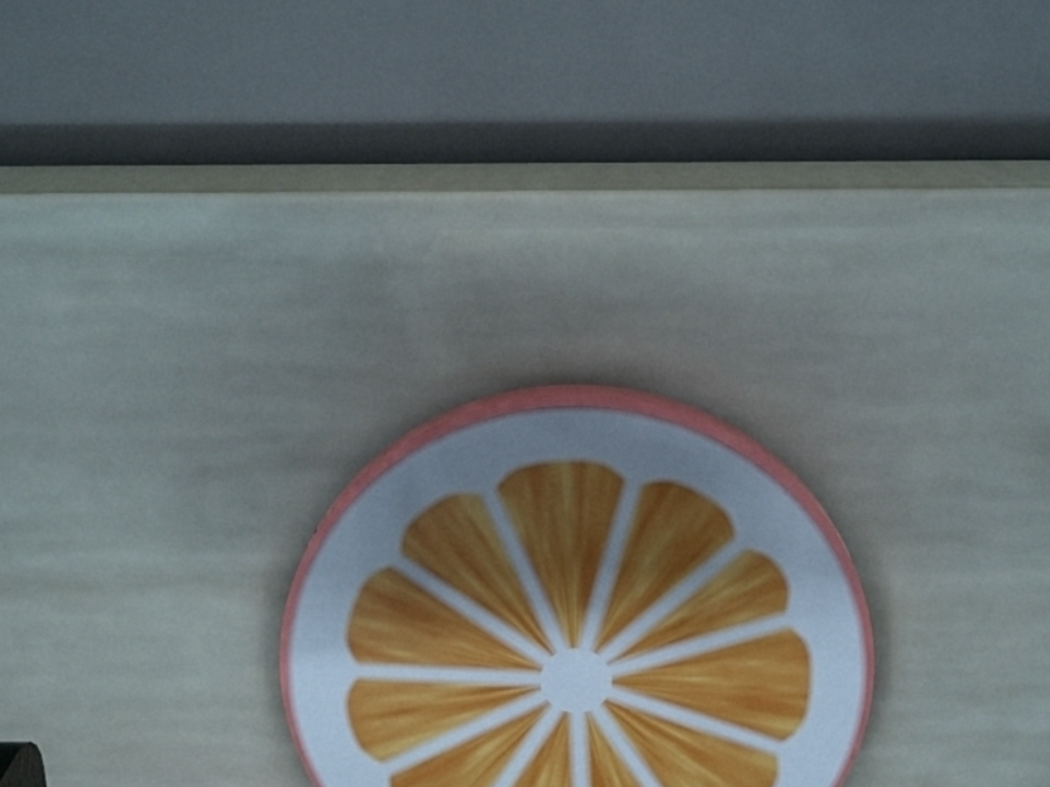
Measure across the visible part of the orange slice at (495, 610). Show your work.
True span ≈ 5.6 cm
Edges: (285, 610), (867, 610)
Span in the image = 867 - 285 = 582 px
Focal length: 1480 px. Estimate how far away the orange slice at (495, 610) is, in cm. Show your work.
Distance = focal length · true span / span in the image = 1480 · 5.6 / 582 = 14.2 cm
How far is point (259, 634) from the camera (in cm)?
15.0
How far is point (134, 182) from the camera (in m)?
0.14
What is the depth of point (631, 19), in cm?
15.0
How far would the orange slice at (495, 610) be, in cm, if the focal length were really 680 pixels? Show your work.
Distance = focal length · true span / span in the image = 680 · 5.6 / 582 = 6.5 cm
